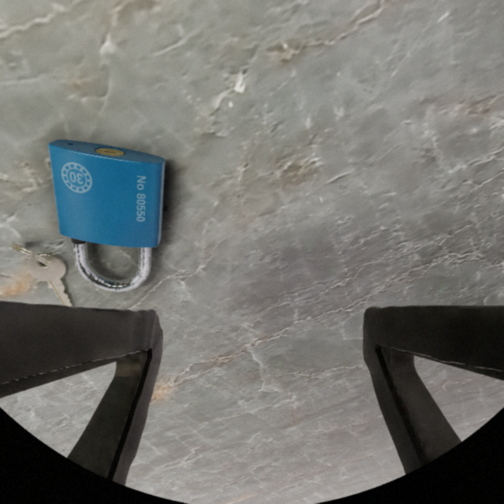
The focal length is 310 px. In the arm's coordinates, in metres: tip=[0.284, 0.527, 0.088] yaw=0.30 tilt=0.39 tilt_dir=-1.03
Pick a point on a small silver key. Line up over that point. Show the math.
Small silver key: pixel (48, 272)
Where the gripper would land: (247, 239)
Gap right in the picture ≈ -0.089 m
Gap up in the picture ≈ -0.010 m
Picture right, in the arm's axes = (cos(yaw), sin(yaw)) = (cos(0.30), sin(0.30)) = (0.955, 0.296)
Picture up, in the arm's axes = (-sin(yaw), cos(yaw)) = (-0.296, 0.955)
Move = gap right × picture right + gap up × picture up = -0.089 × (0.955, 0.296) + (-0.010) × (-0.296, 0.955) = (-0.082, -0.036) m
New position = tip + move = (0.284, 0.527) + (-0.082, -0.036) = (0.202, 0.491) m
Distance to move = √((-0.082)² + (-0.036)²) = 0.090 m
Lined up to begin with (within 0.02 m)? 0.090 ≥ 0.02, so no
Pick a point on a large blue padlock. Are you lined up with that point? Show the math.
Large blue padlock: pixel (131, 216)
Where the gripper would land: (247, 239)
Gap right in the picture ≈ -0.044 m
Gap up in the picture ≈ 0.020 m
Picture right, in the arm's axes = (cos(yaw), sin(yaw)) = (cos(0.30), sin(0.30)) = (0.955, 0.296)
Picture up, in the arm's axes = (-sin(yaw), cos(yaw)) = (-0.296, 0.955)
Move = gap right × picture right + gap up × picture up = -0.044 × (0.955, 0.296) + 0.020 × (-0.296, 0.955) = (-0.048, 0.006) m
New position = tip + move = (0.284, 0.527) + (-0.048, 0.006) = (0.236, 0.533) m
Distance to move = √((-0.048)² + 0.006²) = 0.048 m
Lined up (within 0.02 m)? 0.048 ≥ 0.02, so no
